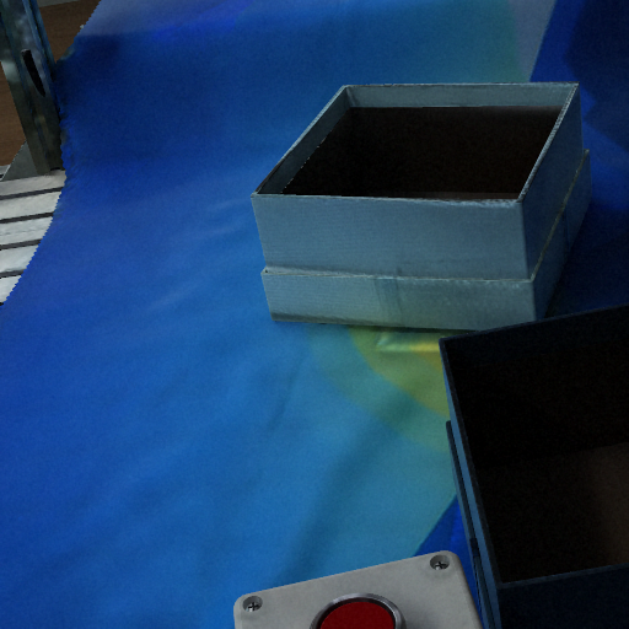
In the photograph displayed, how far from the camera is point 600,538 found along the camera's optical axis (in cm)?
48.5

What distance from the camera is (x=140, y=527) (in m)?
0.549

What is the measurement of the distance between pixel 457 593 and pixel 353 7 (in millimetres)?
596

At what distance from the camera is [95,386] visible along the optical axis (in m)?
0.655

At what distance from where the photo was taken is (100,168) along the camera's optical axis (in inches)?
34.46

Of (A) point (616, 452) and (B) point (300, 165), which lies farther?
(B) point (300, 165)

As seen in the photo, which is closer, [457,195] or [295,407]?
[295,407]

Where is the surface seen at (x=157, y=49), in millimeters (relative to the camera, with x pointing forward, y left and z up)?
(897, 116, 196)

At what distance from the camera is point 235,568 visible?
1.696 ft

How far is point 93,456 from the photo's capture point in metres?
0.604

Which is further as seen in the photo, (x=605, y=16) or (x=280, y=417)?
(x=605, y=16)

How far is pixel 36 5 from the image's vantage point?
2.865ft

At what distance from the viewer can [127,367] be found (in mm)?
664

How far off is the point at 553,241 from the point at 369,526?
0.656ft

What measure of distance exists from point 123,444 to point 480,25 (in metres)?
0.430

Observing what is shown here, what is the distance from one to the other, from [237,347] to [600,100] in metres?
0.338

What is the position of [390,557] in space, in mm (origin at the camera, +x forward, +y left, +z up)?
(506, -31, -101)
